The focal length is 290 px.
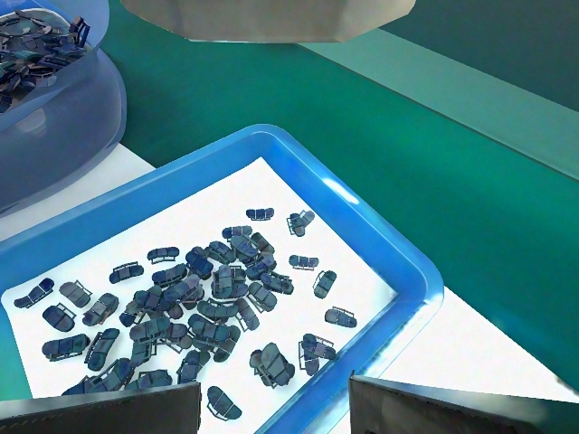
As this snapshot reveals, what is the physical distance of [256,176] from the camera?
331 mm

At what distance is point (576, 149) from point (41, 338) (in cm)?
64.6

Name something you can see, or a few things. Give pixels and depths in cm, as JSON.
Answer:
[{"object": "white liner", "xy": [201, 220], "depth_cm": 29.6}, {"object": "blue tray", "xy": [143, 192], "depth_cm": 27.7}]

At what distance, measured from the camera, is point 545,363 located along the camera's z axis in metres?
0.251

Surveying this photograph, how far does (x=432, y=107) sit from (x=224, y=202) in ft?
1.125

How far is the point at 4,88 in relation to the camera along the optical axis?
24.6cm

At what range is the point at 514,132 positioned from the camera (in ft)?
1.353

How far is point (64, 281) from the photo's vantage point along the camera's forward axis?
253mm

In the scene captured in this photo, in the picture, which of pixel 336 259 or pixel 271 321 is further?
pixel 336 259

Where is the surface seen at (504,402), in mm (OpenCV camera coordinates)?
(28, 24, 37)

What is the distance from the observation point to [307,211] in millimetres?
307

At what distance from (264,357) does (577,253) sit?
35.1 centimetres

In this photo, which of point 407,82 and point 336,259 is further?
point 407,82

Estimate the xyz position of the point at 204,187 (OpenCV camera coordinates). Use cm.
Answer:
(-9.3, -3.2, 31.5)

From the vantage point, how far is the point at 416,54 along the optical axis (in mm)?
512

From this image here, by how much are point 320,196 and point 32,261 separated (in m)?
0.262

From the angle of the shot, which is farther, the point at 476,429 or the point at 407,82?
the point at 407,82

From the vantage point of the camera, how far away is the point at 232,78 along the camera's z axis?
446mm
